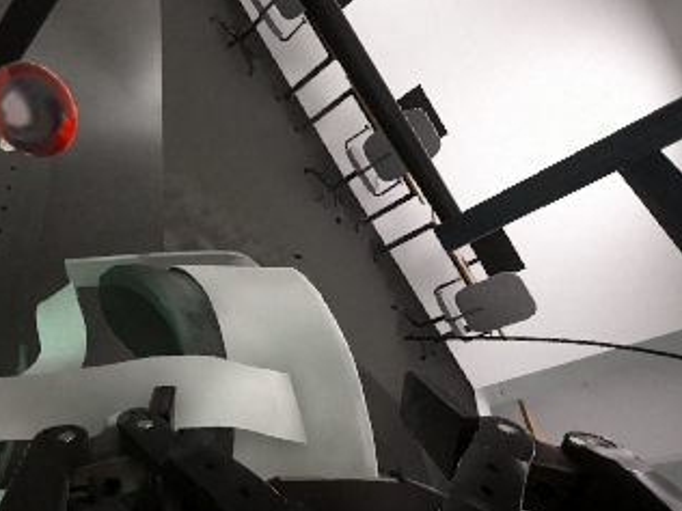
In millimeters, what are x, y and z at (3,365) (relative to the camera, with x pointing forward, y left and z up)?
(227, 240, -77)

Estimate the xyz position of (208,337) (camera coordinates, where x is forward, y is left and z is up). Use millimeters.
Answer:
(167, 61, -36)

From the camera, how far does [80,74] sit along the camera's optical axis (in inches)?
19.91

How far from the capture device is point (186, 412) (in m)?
0.12

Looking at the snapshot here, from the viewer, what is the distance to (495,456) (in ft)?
0.35

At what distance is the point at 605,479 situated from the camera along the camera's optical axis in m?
0.12

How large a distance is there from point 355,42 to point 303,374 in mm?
336

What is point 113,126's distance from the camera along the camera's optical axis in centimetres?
51.6

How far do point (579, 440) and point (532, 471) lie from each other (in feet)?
0.05

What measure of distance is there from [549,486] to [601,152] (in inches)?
16.40

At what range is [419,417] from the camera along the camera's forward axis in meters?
0.15

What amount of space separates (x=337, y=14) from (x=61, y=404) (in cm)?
39.3

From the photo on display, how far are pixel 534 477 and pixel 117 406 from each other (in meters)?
0.12

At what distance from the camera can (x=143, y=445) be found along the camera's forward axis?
3.22 inches

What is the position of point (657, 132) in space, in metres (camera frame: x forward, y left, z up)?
(0.470, -0.244, 0.097)

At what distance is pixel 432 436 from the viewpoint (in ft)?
0.47

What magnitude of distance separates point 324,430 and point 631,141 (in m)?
0.43

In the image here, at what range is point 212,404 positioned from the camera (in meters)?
0.13
